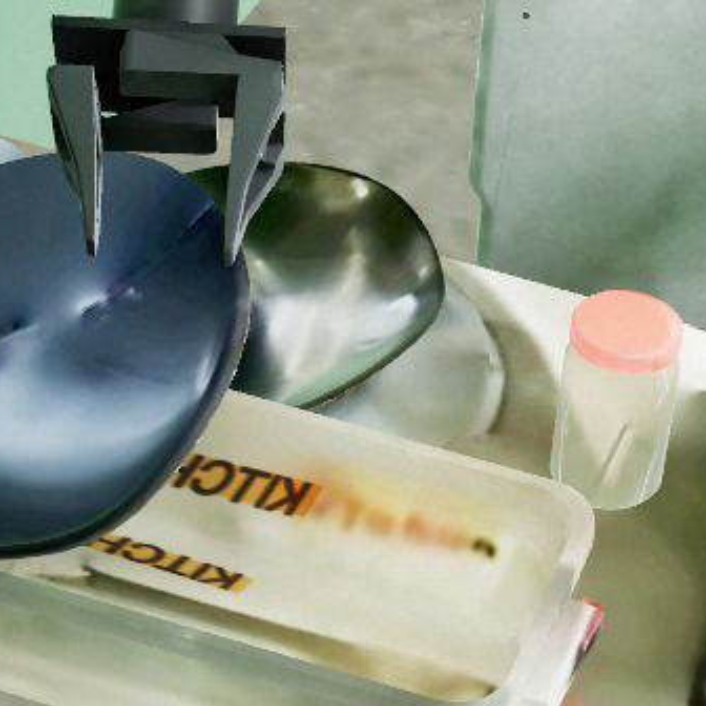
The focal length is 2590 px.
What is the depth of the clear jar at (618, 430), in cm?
129.5
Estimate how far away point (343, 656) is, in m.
1.21
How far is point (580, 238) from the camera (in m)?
1.59
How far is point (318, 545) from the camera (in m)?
1.24
